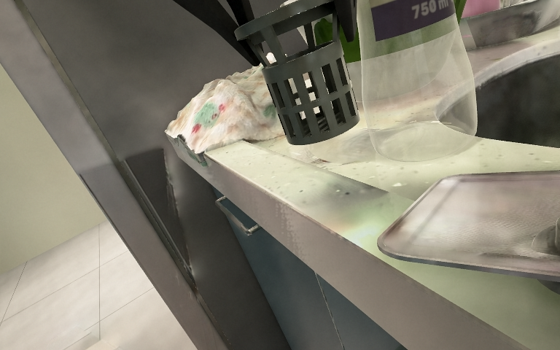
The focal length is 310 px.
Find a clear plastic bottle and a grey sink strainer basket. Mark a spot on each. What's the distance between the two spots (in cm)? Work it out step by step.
Clear plastic bottle: at (421, 94), depth: about 20.4 cm
Grey sink strainer basket: at (344, 99), depth: about 16.3 cm
Offset in the image plane: about 6.2 cm
Depth offset = 20.4 - 16.3 = 4.1 cm
Total distance = sqrt(offset in the image plane^2 + depth offset^2) = sqrt(6.2^2 + 4.1^2) = 7.4 cm
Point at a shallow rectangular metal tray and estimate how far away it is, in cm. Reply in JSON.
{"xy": [466, 229], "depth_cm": 12.2}
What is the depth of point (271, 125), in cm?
38.7
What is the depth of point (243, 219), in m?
0.546
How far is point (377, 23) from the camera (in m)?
0.200
